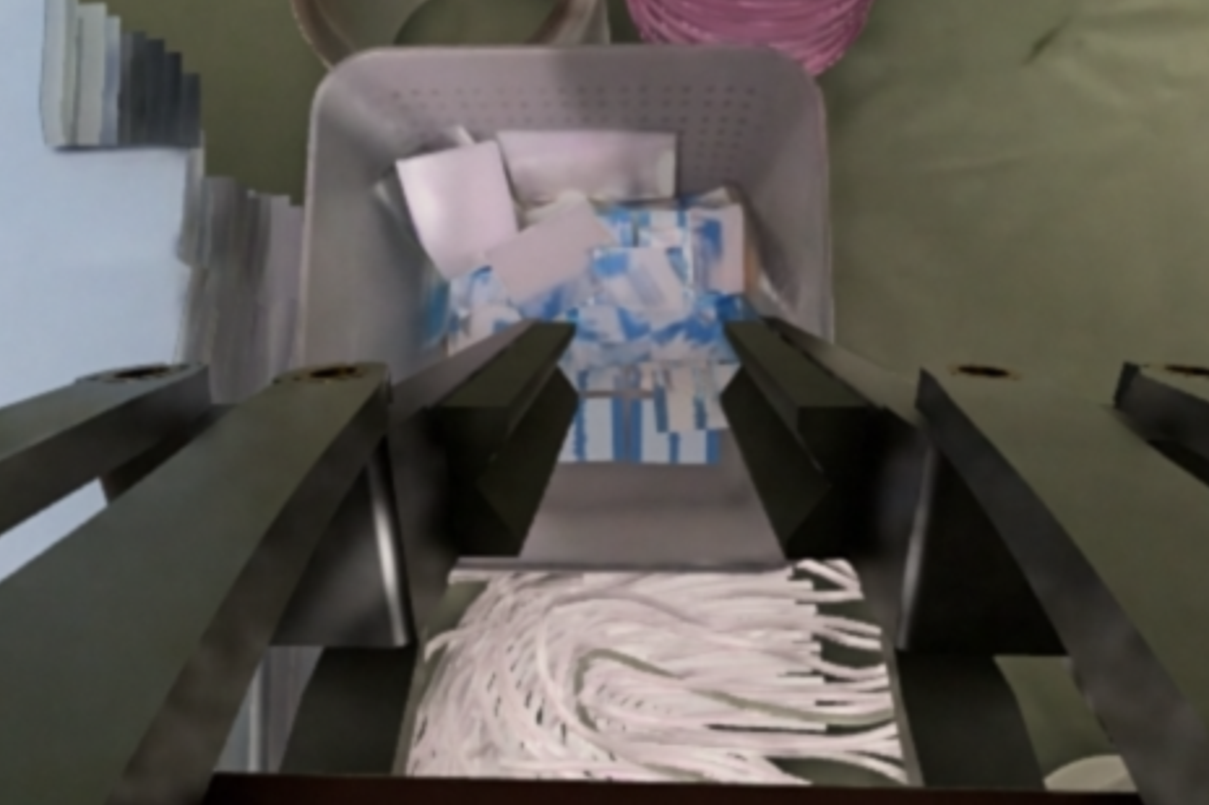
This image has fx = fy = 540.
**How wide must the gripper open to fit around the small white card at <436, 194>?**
32 millimetres

